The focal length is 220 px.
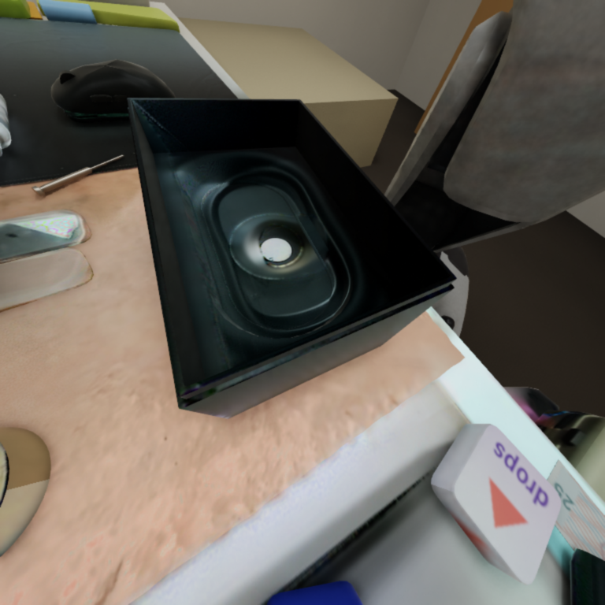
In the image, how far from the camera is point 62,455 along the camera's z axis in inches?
4.23

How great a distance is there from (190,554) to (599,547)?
223 millimetres

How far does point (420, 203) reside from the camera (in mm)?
590

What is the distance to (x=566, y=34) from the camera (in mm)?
167

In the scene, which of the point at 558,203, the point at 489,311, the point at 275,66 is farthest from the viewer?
the point at 275,66

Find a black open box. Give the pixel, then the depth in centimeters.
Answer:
(318, 288), 13.7 centimeters

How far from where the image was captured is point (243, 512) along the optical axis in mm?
108

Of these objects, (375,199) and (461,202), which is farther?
(461,202)

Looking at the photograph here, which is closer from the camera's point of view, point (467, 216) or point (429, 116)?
point (429, 116)

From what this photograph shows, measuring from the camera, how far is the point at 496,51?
0.235 metres

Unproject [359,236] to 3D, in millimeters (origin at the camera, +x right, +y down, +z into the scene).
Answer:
(37, -42, 141)

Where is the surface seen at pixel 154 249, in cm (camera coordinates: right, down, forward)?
(-5.6, -2.0, 8.3)

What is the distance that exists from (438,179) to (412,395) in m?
0.602

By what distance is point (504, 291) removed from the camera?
1.275 meters

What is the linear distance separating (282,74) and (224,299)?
68.48 inches

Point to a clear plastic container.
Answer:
(62, 271)

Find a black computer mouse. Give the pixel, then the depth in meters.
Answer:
(80, 83), 0.217 meters

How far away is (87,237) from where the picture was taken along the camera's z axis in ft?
0.545

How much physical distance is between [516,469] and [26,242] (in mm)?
345

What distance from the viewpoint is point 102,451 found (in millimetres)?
110
